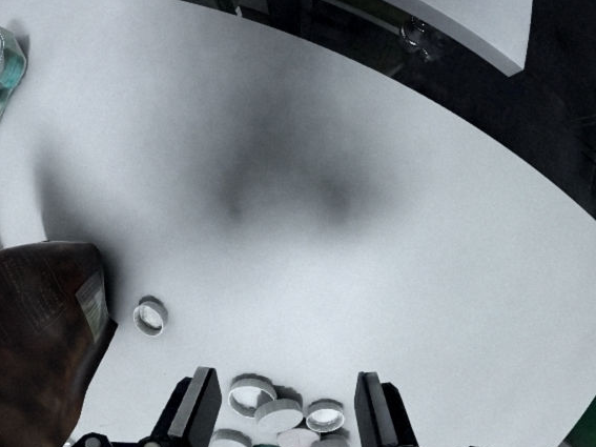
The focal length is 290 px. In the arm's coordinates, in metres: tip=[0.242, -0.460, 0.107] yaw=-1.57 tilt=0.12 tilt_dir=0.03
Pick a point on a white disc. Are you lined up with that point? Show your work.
White disc: at (230, 445)
Where the gripper would land: (293, 296)
Gap right in the image ≈ -0.060 m
Gap up in the image ≈ -0.163 m
Image right, in the arm's axes = (cos(yaw), sin(yaw)) = (cos(-1.57), sin(-1.57)) = (0.001, -1.000)
Image up, in the arm's axes = (-sin(yaw), cos(yaw)) = (1.000, 0.001)
Move = gap right × image right + gap up × image up = -0.060 × (0.001, -1.000) + (-0.163) × (1.000, 0.001) = (-0.163, 0.060) m
New position = tip + move = (0.242, -0.460) + (-0.163, 0.060) = (0.079, -0.400) m
Distance to move = √((-0.163)² + 0.060²) = 0.174 m
Lined up (within 0.02 m)? 0.174 ≥ 0.02, so no
